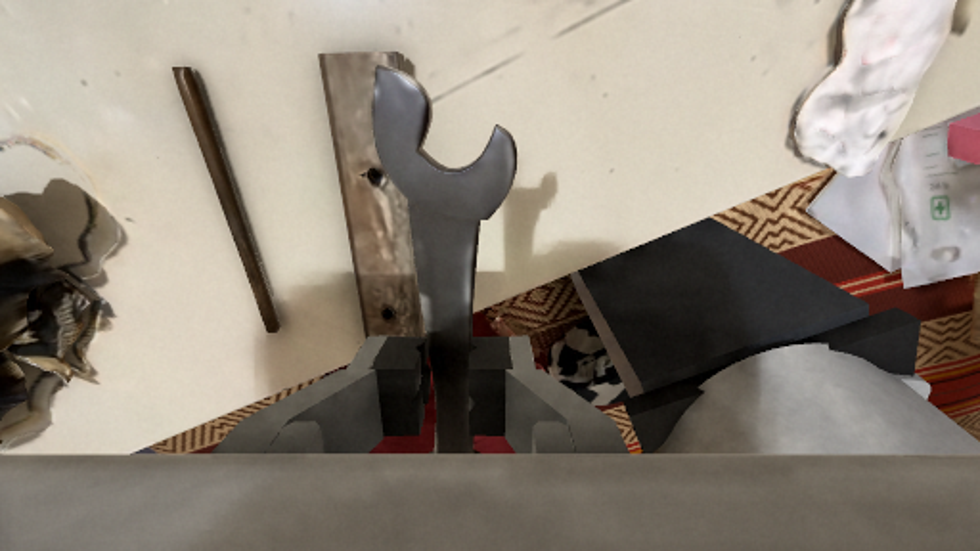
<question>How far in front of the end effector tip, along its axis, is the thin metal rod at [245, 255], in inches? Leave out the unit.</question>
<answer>3.4</answer>
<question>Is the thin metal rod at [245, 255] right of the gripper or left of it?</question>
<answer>left</answer>
